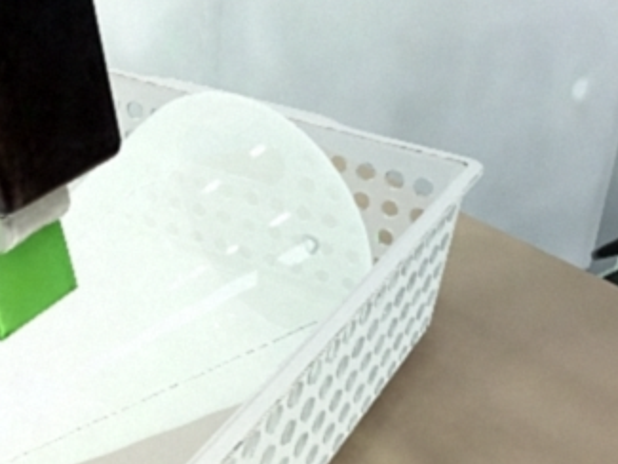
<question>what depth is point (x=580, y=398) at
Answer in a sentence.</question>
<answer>In camera coordinates, point (x=580, y=398) has a depth of 38.6 cm.</answer>
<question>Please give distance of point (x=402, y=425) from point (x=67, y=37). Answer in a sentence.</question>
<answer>The distance from point (x=402, y=425) to point (x=67, y=37) is 22.3 cm.</answer>
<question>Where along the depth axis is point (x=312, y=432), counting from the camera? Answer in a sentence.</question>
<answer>Measured from the camera, point (x=312, y=432) is 29.7 cm away.</answer>
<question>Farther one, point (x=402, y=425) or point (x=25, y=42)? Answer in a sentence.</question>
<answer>Of point (x=402, y=425) and point (x=25, y=42), the camera is farther from point (x=402, y=425).</answer>
